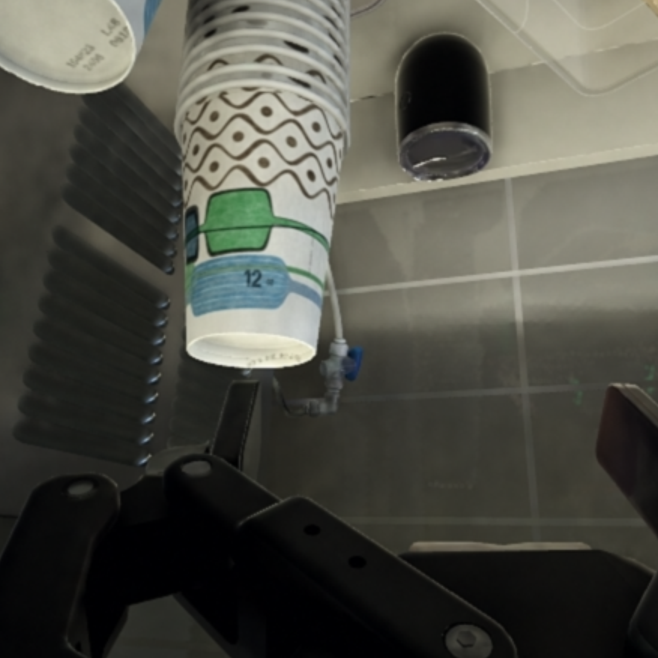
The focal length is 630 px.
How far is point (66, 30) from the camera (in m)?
0.214
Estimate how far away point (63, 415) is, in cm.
29.7
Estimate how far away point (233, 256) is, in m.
0.269
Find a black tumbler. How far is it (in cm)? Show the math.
Pixel: (439, 114)
Edges: (440, 33), (445, 179)
Apparent size = √((445 − 440)² + (179 − 33)²) = 146 px
Real size ≈ 12.6 cm
Distance from the camera = focal length × real size ÷ apparent size = 630 × 12.6 ÷ 146 = 54.4 cm
